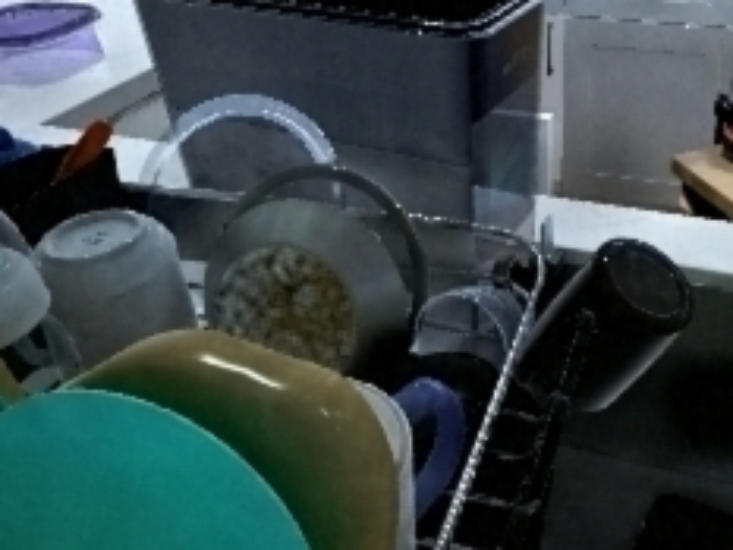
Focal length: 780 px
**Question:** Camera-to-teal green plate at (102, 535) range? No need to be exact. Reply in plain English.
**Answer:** The depth is 11 in.

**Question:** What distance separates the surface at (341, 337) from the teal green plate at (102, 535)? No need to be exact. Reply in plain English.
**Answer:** Just about 8 in.

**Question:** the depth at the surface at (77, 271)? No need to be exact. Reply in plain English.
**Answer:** The surface at (77, 271) sits about 18 in away.

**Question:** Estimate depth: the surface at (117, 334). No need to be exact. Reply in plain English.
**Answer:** 19 in, roughly.

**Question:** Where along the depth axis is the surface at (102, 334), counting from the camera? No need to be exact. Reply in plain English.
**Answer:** Estimated at 19 in.

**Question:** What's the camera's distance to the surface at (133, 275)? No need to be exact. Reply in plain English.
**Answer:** The depth is 18 in.

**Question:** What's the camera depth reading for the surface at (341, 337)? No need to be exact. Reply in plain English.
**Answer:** Approximately 18 in.

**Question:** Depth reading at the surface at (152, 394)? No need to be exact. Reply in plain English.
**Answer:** 11 in from the camera.

